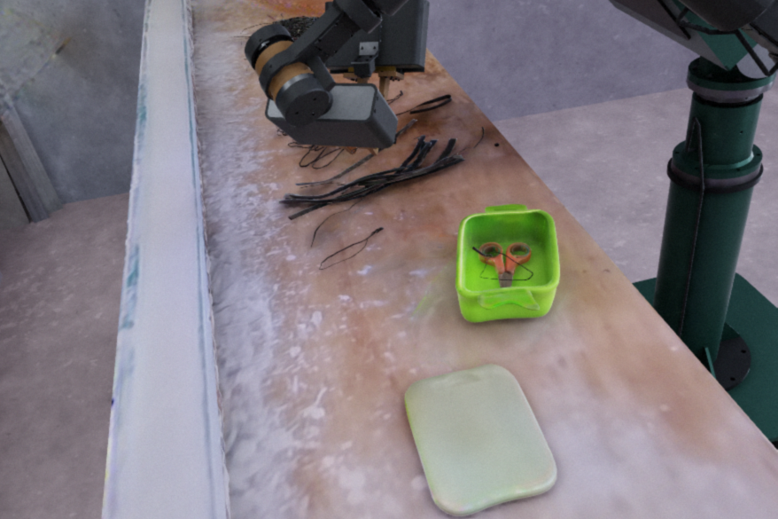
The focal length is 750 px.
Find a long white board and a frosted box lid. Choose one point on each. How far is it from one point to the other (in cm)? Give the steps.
Long white board: pixel (151, 443), depth ≈ 72.7 cm
Frosted box lid: pixel (477, 418), depth ≈ 72.8 cm
Gap in the image plane ≈ 31.6 cm
Depth gap = 72.8 - 72.7 = 0.1 cm
Distance = √(gap in the image plane² + depth gap²) = √(31.6² + 0.1²) = 31.6 cm
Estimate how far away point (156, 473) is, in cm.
69.6
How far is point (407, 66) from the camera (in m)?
1.048
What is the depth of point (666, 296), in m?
1.412
